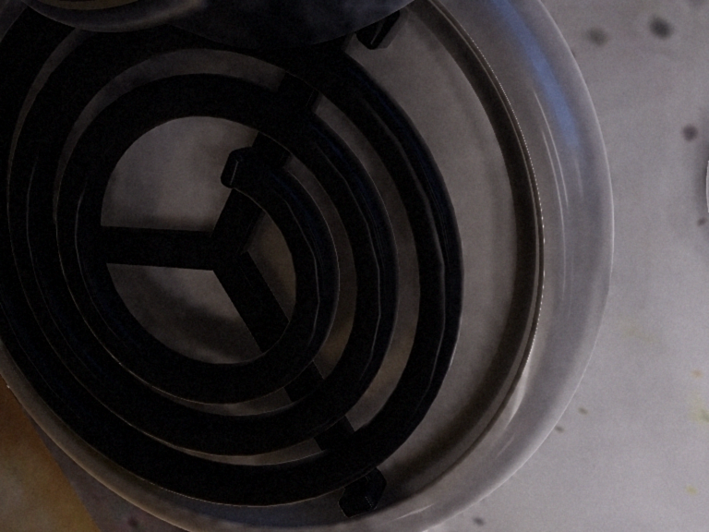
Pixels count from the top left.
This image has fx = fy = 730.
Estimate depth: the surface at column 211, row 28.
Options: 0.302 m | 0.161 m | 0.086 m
0.086 m
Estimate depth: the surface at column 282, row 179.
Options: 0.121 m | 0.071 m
0.121 m
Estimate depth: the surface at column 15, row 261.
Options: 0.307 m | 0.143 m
0.143 m
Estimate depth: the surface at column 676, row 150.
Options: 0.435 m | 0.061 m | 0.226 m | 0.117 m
0.117 m
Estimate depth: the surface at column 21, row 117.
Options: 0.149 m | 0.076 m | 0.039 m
0.149 m
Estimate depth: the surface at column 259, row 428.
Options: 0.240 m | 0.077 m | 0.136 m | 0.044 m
0.136 m
